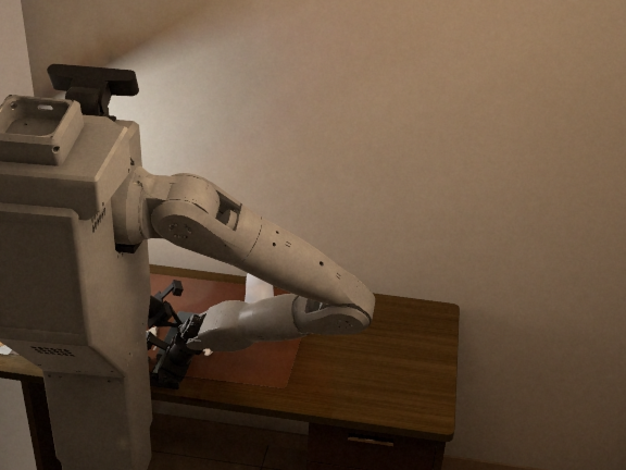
From the viewpoint of this photo, the spot at pixel (550, 249) is 245 centimetres away.
The scene depth at the spot at pixel (563, 271) is 248 centimetres.
From the viewpoint of this photo, the spot at pixel (391, 358) is 233 centimetres away.
From the lens, the spot at pixel (26, 119) is about 146 centimetres away.
The real-world distance between the spot at pixel (26, 119) and the spot at pixel (327, 351) is approximately 116 centimetres.
Taking depth into account, the spot at pixel (563, 271) and the spot at pixel (161, 39) are 135 centimetres apart.
Looking through the camera, the spot at pixel (370, 408) is about 216 centimetres away.
The camera sees the spot at pixel (161, 39) at a depth of 233 centimetres.
